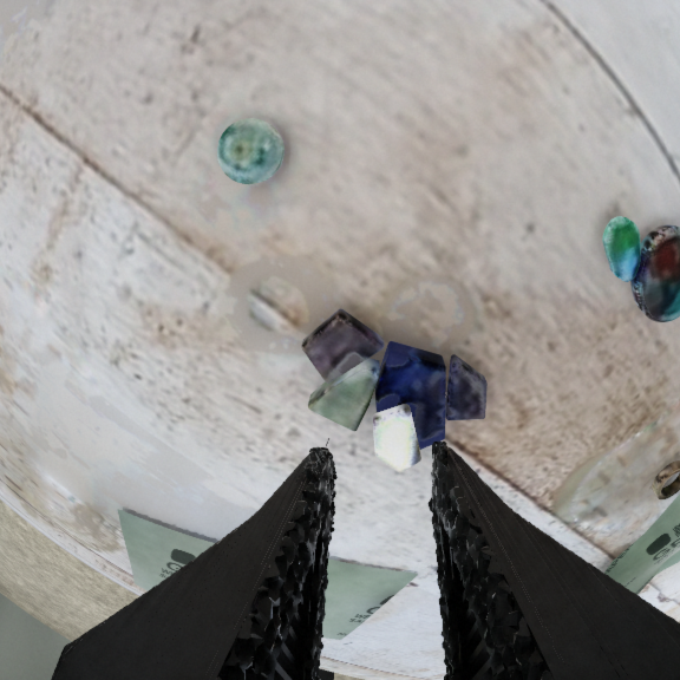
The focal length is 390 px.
**Question:** Report the horizontal and vertical correction that brings the gripper in line with the dark multicolour oval stone at (671, 269). In cm, please. Leave out the unit. Positive means right and up.
**Answer:** (8.4, 5.2)

**Question:** Horizontal and vertical move so the jaws point at the small green round stone at (255, 152) (cm)? Leave out the unit. Use signs: + is right and up.
**Answer:** (-3.1, 7.4)

**Question:** Determine the axial distance between the fingertips and the purple stone slab at (475, 387). In cm, please. Leave out the unit.
**Answer:** 1.7

**Question:** Required end-effector translation to the grey green stone at (339, 393) (cm)? Leave out the unit. Positive means right and up and forward.
**Answer:** (-1.2, 1.2, 1.4)

